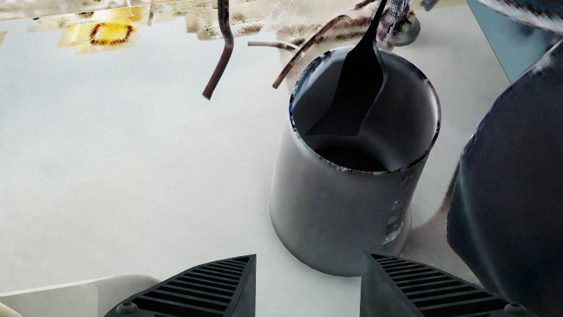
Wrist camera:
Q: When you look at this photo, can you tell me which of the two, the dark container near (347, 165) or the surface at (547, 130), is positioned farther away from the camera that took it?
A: The dark container near (347, 165), I'd say.
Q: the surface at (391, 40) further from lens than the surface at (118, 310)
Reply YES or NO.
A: YES
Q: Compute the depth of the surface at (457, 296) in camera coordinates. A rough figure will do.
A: 10 centimetres from the camera.
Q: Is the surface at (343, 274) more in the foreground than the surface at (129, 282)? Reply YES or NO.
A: NO
